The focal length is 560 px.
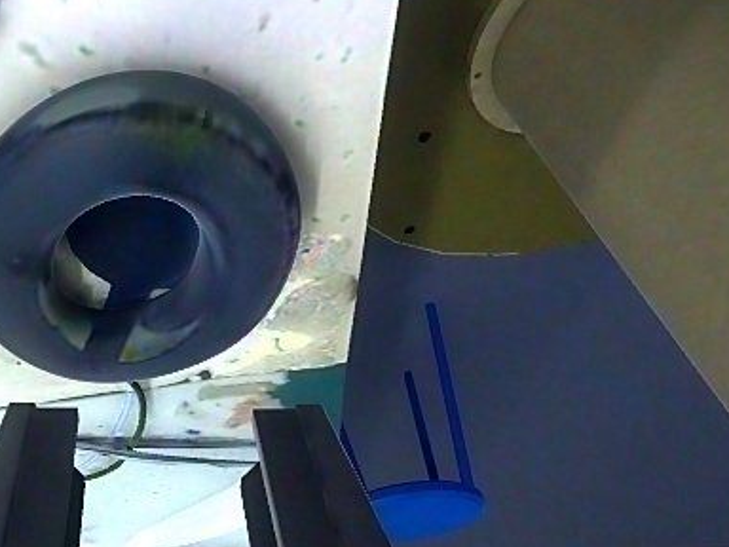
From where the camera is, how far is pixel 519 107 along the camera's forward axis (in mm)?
572

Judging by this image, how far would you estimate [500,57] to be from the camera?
0.590 m

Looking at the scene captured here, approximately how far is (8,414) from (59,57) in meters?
0.073

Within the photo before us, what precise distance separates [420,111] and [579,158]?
0.592 feet

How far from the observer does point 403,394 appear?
5.907ft

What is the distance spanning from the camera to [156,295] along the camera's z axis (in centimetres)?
16.1

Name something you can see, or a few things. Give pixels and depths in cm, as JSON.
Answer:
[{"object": "dark ear cushion ring", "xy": [188, 219], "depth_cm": 14.2}]

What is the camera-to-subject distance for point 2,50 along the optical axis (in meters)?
0.099

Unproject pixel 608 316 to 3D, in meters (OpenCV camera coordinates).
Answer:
(0.512, 0.127, 1.716)

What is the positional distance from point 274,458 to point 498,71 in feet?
1.823

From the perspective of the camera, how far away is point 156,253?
0.482 feet

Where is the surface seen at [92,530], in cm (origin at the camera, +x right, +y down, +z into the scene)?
(-16.2, 15.7, 29.2)

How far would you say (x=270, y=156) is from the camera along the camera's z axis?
0.393 ft

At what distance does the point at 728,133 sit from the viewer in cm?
42.6

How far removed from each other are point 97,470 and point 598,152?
397mm
